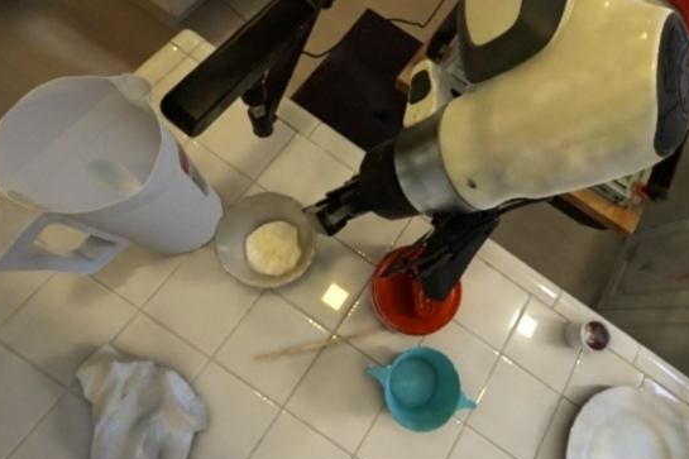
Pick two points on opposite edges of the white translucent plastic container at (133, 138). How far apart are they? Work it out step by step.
Real size ≈ 19.3 cm
Edge pixels: (81, 76), (93, 272)
Apparent size = √((93 - 81)² + (272 - 76)²) = 196 px
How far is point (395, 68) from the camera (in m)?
1.317
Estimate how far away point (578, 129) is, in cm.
18.6
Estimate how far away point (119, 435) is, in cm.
40.2
